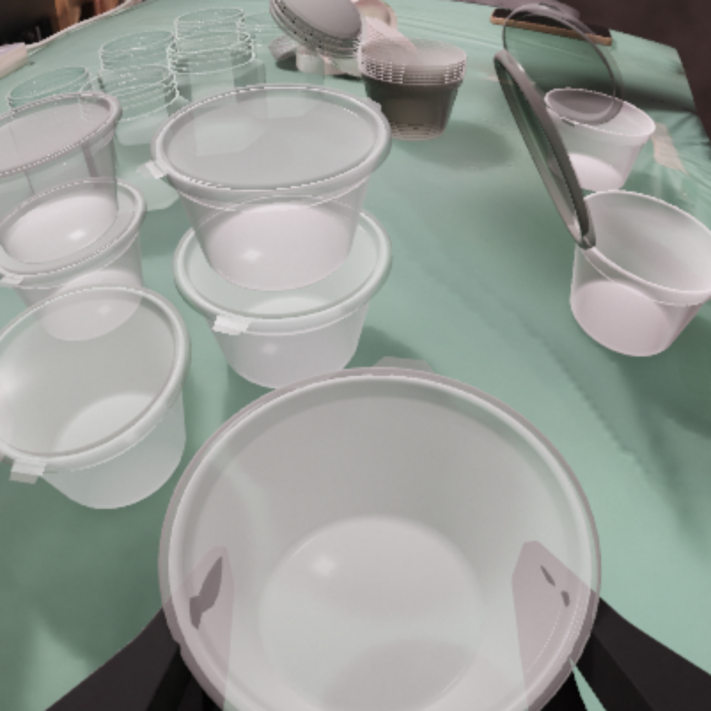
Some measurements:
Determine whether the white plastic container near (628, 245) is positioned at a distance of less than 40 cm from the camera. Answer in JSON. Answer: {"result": true}
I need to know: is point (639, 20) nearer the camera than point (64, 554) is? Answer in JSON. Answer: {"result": false}
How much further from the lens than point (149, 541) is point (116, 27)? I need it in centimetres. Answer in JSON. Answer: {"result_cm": 46.0}
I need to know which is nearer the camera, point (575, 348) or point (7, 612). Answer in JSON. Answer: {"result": "point (7, 612)"}
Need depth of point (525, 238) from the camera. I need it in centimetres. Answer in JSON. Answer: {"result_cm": 26.7}
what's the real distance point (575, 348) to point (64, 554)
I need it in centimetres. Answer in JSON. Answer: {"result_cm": 20.3}
